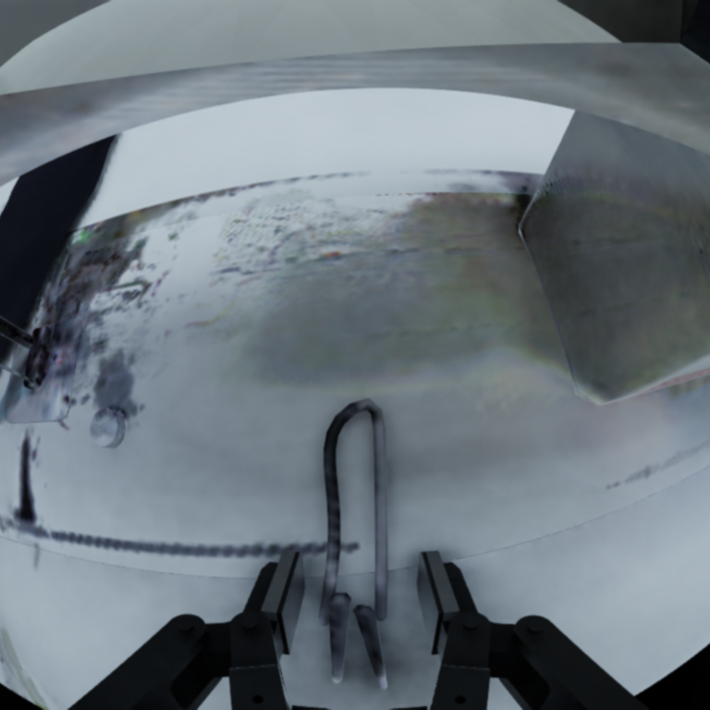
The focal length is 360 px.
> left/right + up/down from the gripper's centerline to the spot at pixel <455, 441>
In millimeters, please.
Shift it 40 mm right and 46 mm up.
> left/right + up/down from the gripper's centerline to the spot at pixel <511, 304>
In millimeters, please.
Shift it 76 mm right and 106 mm up.
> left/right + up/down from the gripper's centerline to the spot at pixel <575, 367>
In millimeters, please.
Shift it 99 mm right and 76 mm up.
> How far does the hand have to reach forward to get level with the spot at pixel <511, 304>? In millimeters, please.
The spot at pixel <511, 304>: 61 mm.
